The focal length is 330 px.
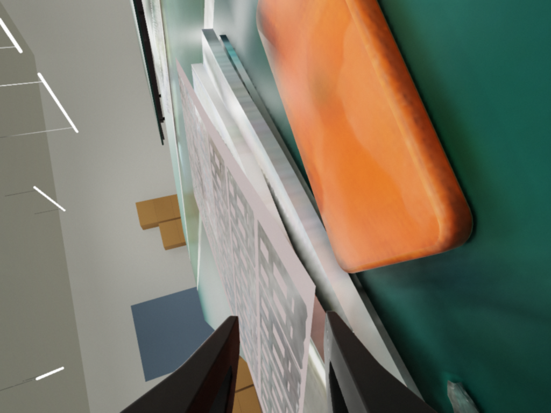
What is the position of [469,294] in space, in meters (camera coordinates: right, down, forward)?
(0.067, 0.030, 0.115)

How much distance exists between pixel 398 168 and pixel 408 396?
0.244ft

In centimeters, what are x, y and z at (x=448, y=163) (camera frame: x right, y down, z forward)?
(5.6, -1.4, 10.7)

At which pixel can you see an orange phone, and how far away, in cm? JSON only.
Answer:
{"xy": [372, 220], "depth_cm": 13.8}

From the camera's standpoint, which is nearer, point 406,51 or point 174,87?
point 406,51

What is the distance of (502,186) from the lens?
95 millimetres

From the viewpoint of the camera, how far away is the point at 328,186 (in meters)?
0.168

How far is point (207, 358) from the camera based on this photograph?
7.9cm

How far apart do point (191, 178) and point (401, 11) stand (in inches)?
45.77

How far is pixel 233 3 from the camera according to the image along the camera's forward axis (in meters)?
0.287

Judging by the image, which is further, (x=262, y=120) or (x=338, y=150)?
(x=262, y=120)

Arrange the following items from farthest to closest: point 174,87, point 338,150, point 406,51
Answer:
point 174,87, point 338,150, point 406,51

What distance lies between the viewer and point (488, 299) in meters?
0.108

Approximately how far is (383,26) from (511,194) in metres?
0.071

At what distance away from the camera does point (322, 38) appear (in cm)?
14.2

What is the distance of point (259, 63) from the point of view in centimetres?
26.1

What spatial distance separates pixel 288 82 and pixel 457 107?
103 mm

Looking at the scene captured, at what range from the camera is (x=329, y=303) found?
0.178m
